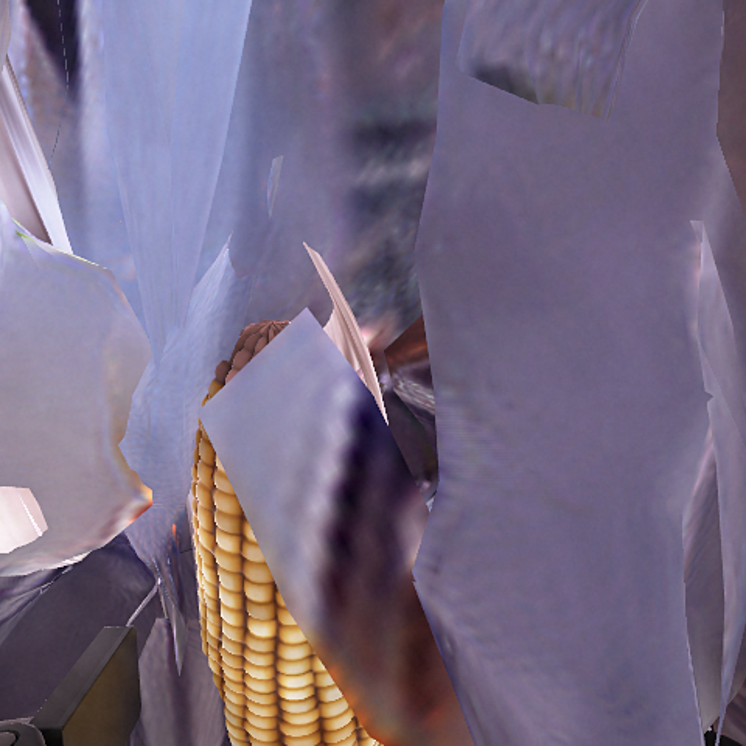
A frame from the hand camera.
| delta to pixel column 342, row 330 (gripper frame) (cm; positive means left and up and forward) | -1.0, 7.4, 0.6 |
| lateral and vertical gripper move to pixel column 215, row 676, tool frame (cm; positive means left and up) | 2.2, -1.3 |
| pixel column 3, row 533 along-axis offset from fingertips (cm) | 0.5 |
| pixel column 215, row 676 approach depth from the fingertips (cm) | 0.9 |
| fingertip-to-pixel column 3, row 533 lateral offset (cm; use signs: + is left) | 7.2 |
